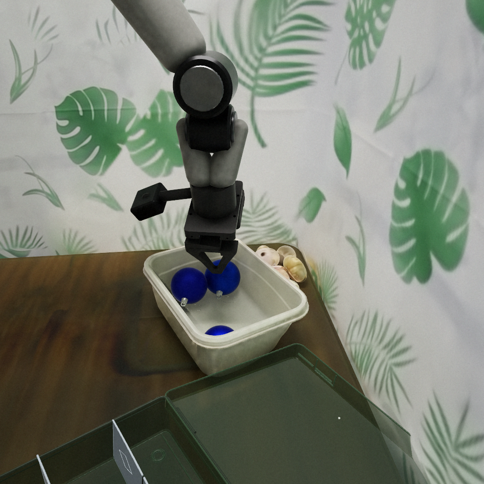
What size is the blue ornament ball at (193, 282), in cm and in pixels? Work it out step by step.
Actual size ≈ 5.4 cm
Edge pixels: (172, 293), (205, 277)
Size in pixels = √((205 - 172)² + (293 - 277)²) = 37 px
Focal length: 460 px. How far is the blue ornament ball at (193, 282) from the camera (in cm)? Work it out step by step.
Depth = focal length × actual size / size in pixels = 460 × 5.4 / 37 = 67.1 cm
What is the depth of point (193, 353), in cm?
58.3
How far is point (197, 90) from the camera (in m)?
0.480
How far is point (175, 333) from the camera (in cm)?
63.9
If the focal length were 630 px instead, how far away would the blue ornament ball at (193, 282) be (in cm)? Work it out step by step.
Depth = focal length × actual size / size in pixels = 630 × 5.4 / 37 = 91.9 cm
